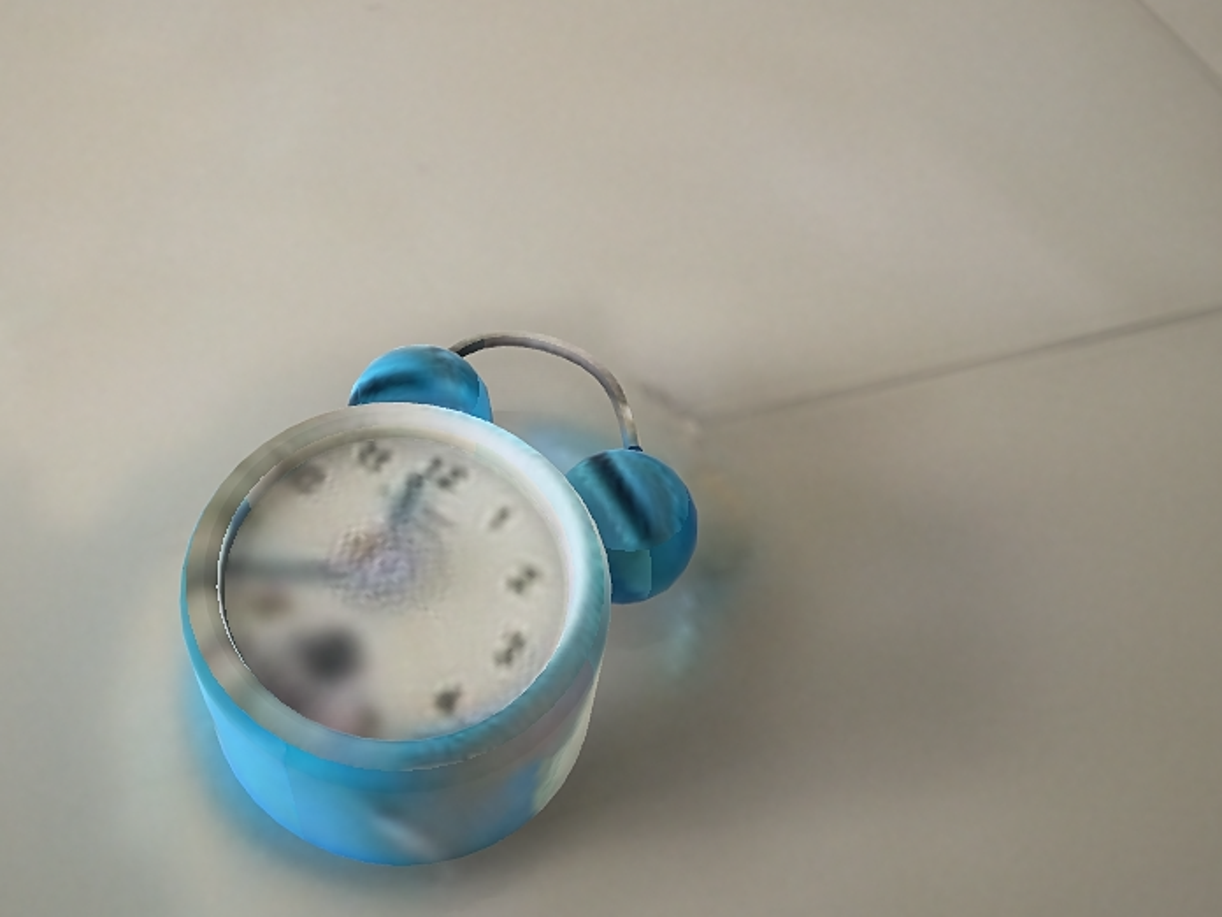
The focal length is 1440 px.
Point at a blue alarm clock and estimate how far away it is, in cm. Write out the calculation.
Location: (381, 547)
Opposite edges: (226, 759), (642, 447)
Span in pixels = sqrt((642 - 226)**2 + (759 - 447)**2) = 520 px
Real span ~ 12.7 cm
Distance from the camera = focal length * real span / span in pixels = 1440 * 12.7 / 520 = 35.2 cm
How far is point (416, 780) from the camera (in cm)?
29.9
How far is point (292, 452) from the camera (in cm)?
35.0
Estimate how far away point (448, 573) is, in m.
0.335
